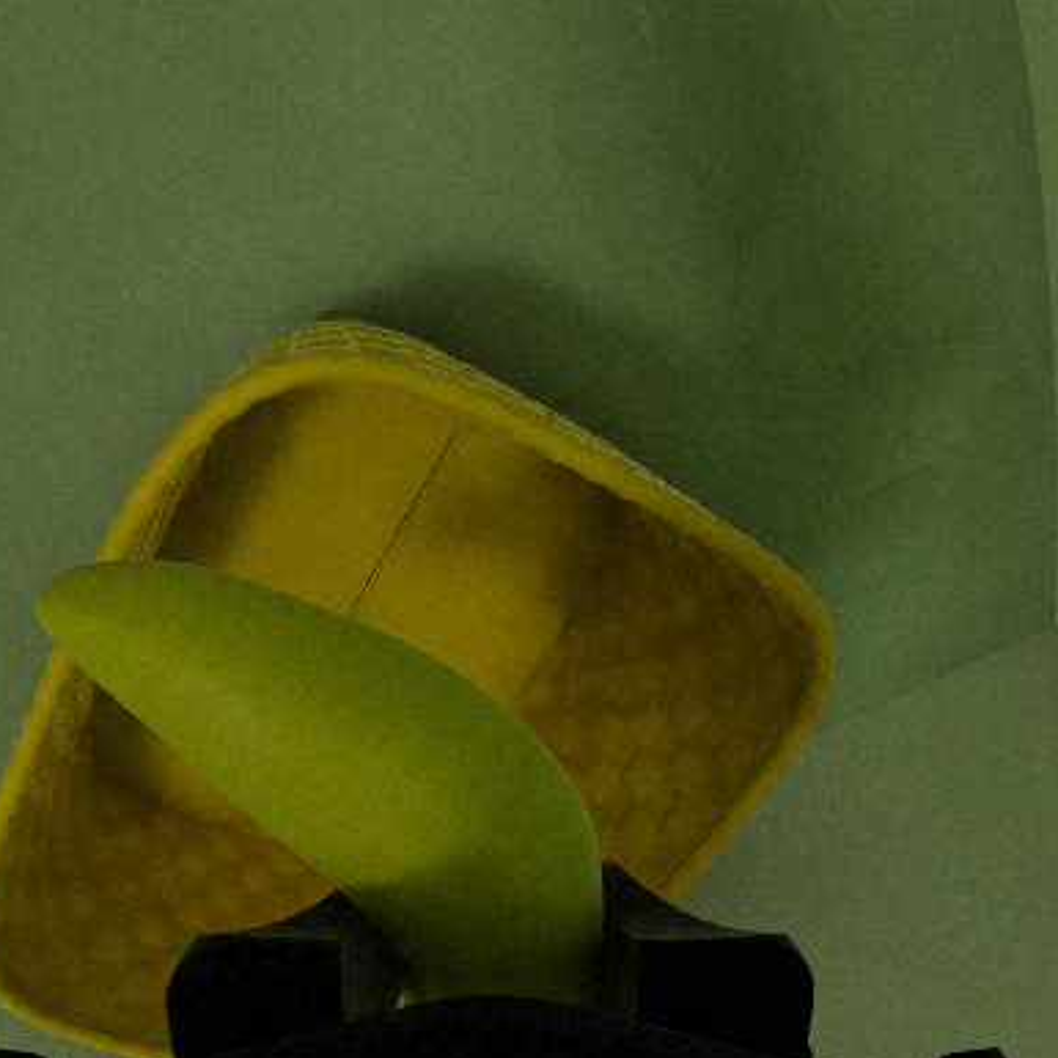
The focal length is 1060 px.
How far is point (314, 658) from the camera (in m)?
0.130
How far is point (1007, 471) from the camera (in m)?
0.368
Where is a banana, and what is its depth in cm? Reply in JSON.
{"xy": [245, 671], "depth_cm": 12.4}
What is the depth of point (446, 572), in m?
0.338
